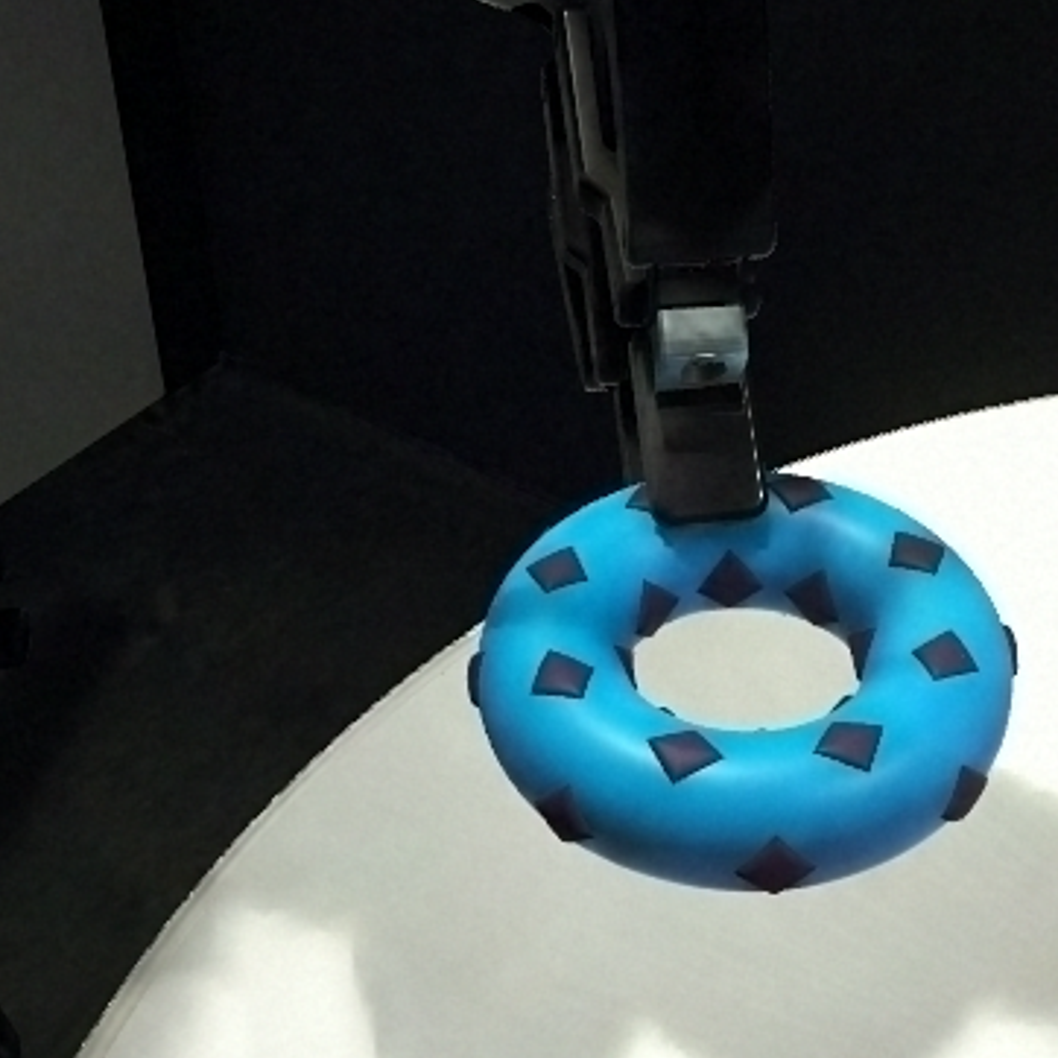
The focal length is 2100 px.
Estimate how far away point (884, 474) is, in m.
0.770
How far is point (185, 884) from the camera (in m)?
2.019
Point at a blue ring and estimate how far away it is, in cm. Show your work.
Pixel: (618, 811)
Edges: (500, 586), (987, 774)
Span in the image = √((987 − 500)² + (774 − 586)²) = 522 px
Physical span ≈ 9.3 cm
Depth = focal length × physical span ÷ span in the image = 2100 × 9.3 ÷ 522 = 37.4 cm
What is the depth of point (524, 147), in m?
2.206
